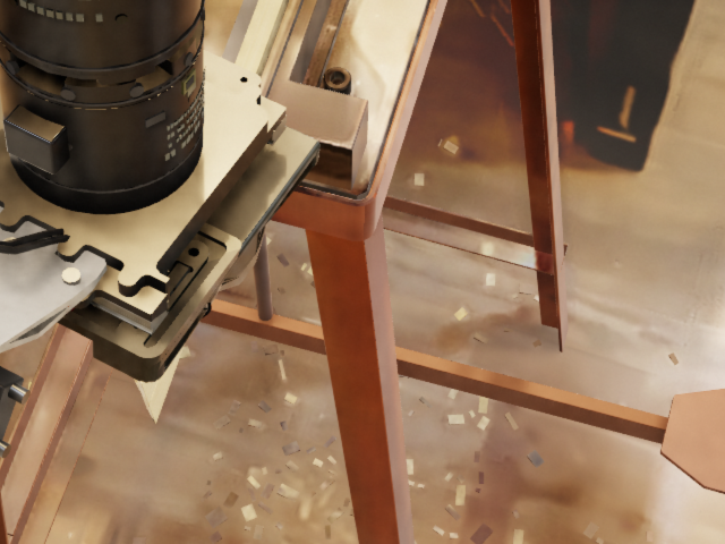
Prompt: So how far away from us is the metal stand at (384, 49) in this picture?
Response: 0.77 meters

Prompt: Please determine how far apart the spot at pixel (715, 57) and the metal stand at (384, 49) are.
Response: 1.21 meters

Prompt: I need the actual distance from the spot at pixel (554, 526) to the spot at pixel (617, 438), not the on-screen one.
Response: 0.12 meters

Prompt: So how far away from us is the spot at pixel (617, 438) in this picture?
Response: 1.69 meters

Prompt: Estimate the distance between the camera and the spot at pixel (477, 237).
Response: 1.58 meters

